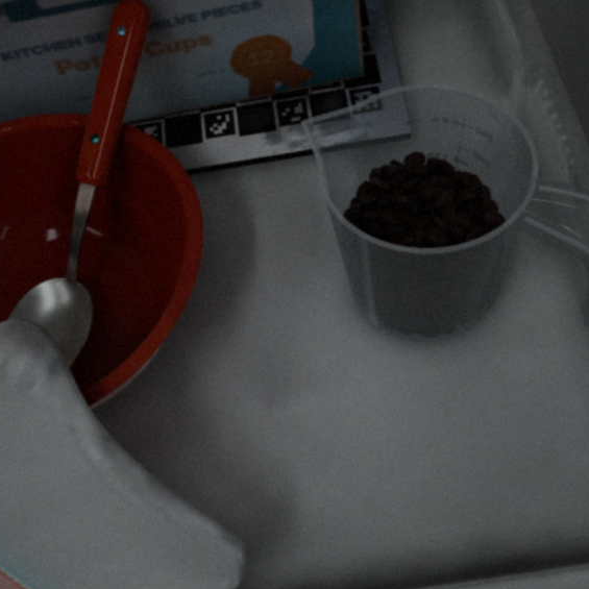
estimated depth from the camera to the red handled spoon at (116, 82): 35.2 centimeters
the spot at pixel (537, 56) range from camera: 39.4 centimeters
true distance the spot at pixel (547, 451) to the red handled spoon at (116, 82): 24.5 centimeters
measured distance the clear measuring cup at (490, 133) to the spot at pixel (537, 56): 10.2 centimeters
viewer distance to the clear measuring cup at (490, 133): 32.0 centimeters
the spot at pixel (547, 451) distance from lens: 32.1 centimeters
